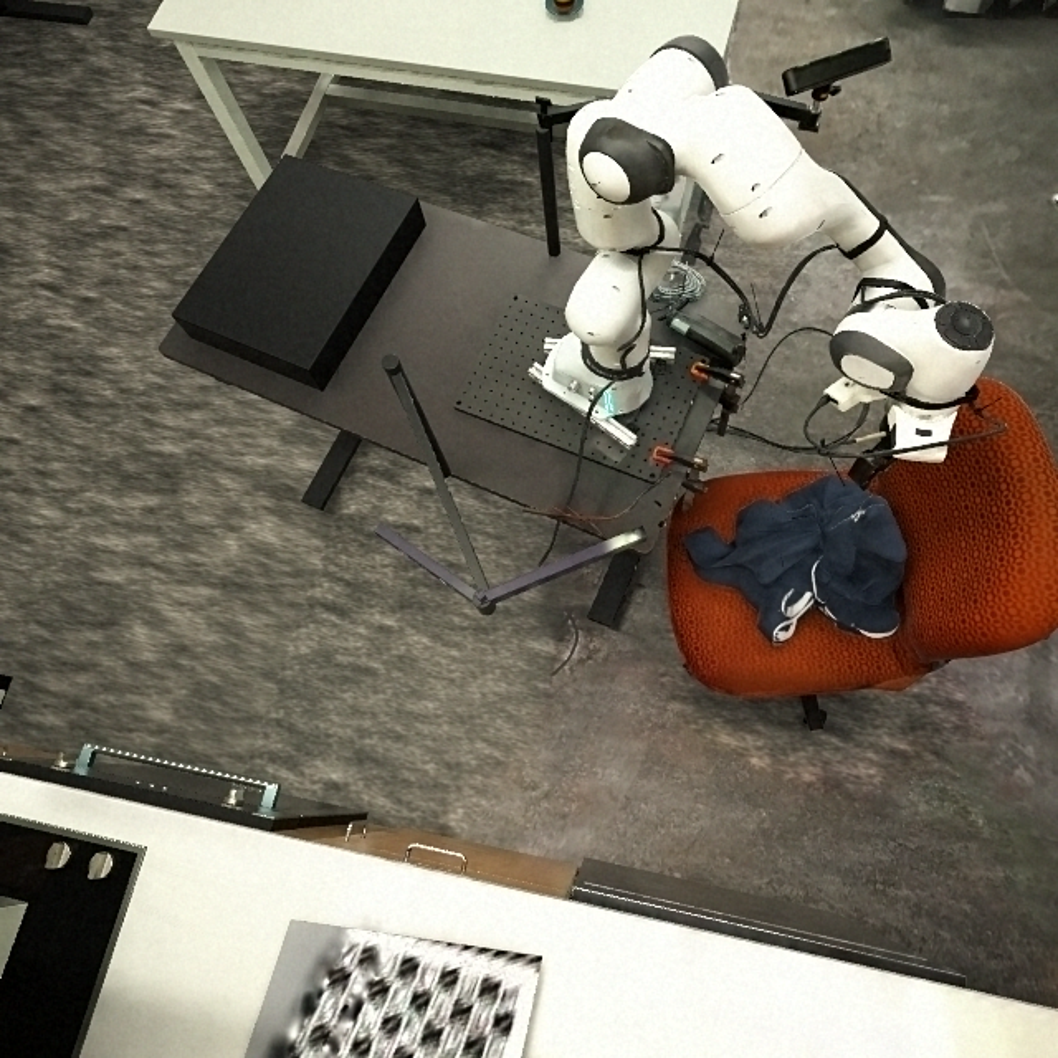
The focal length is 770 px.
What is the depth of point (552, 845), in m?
2.020
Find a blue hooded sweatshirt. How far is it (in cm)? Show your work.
Position in the image: (789, 557)
Edge pixels: (743, 597), (902, 539)
Span in pixels = √((902 − 743)² + (597 − 539)²) = 169 px
Real span ≈ 35.6 cm
Distance = focal length × real span / span in pixels = 770 × 35.6 / 169 = 162.2 cm
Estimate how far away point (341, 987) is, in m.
1.164
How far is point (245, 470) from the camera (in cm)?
248.1
